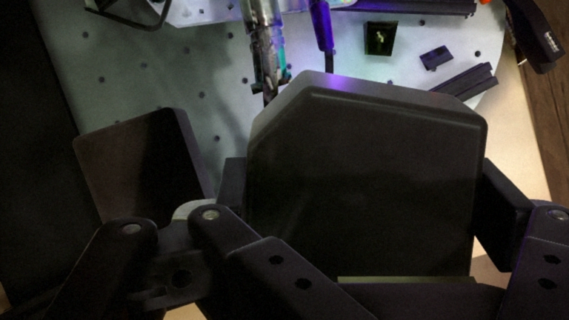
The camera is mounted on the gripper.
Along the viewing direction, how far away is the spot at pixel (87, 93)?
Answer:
411 mm
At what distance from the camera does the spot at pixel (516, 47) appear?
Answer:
412 mm
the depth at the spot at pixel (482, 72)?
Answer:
381 mm
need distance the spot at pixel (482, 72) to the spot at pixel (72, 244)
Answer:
387 mm
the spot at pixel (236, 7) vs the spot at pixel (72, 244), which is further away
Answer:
The spot at pixel (72, 244)
